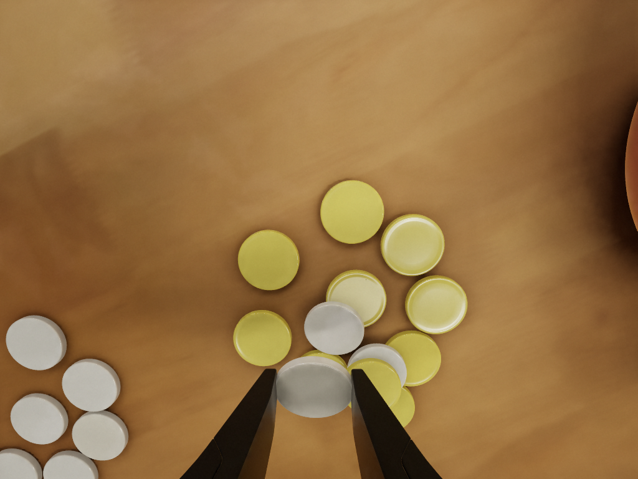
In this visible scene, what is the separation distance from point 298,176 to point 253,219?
2.9 centimetres

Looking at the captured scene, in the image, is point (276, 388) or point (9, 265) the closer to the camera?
point (276, 388)

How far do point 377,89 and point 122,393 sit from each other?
19.5 centimetres

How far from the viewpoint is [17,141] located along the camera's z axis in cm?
15.8

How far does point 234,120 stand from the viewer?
0.15 meters

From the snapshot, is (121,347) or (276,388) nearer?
(276,388)

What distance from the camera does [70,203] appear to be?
0.16 meters

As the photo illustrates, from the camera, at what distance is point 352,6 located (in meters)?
0.14

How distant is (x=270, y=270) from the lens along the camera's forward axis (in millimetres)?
163

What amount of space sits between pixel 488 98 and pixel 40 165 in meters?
0.20

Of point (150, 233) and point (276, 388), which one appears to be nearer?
point (276, 388)

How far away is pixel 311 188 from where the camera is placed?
158 mm

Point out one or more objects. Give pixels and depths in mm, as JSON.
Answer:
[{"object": "white disc", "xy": [313, 375], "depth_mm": 122}, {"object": "yellow disc", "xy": [440, 296], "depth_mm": 163}]

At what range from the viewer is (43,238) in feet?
0.55

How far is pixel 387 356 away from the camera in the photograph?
16.6 cm

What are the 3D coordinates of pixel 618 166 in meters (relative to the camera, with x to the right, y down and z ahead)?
(0.131, -0.032, 0.153)

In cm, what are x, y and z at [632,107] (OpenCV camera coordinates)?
(13.2, -5.5, 14.8)

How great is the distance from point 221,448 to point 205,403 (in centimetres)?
10.3
